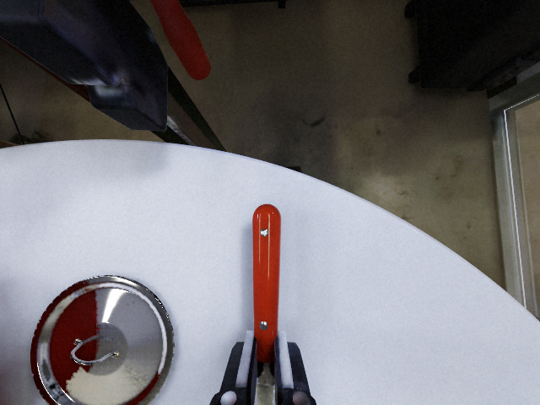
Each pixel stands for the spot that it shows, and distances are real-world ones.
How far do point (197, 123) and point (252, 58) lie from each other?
34.94 inches

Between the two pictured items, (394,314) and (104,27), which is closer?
(104,27)

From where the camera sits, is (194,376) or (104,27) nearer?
(104,27)

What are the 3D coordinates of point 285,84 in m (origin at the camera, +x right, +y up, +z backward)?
(0.083, 0.629, -0.917)

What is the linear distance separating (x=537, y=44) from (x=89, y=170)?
1.320 m

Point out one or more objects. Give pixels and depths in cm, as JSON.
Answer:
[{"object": "silver lid", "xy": [96, 338], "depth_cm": 12.0}, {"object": "fork", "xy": [263, 219], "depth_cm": 9.8}]

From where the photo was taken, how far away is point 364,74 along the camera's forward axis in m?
0.920

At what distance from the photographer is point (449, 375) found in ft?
0.394

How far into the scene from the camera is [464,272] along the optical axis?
125mm

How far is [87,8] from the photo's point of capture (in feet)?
0.198

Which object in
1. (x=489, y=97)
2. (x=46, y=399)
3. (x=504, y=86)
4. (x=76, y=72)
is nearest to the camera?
(x=76, y=72)

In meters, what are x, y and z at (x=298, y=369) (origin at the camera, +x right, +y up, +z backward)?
(0.013, -0.078, -0.080)

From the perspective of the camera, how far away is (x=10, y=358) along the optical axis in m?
0.123

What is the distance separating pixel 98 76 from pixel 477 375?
10.87 inches

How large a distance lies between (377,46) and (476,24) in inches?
16.33

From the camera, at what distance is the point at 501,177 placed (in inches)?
33.57

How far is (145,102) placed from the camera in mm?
85

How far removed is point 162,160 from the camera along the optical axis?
0.133 m
